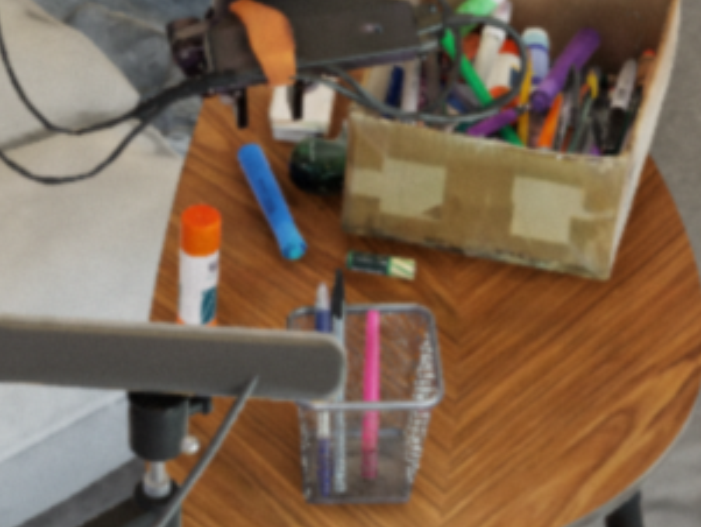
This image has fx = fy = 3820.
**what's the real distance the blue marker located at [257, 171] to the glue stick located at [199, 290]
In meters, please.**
Somewhere around 0.18 m.

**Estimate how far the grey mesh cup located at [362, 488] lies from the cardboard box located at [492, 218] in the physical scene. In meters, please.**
About 0.27 m.

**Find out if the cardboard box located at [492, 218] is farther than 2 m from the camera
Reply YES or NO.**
YES

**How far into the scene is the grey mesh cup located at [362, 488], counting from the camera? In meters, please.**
The depth is 2.55 m.

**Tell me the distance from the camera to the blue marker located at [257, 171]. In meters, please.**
The camera is 2.78 m from the blue marker located at [257, 171].

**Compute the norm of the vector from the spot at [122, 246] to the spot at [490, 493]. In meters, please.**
Best guess: 0.72 m.

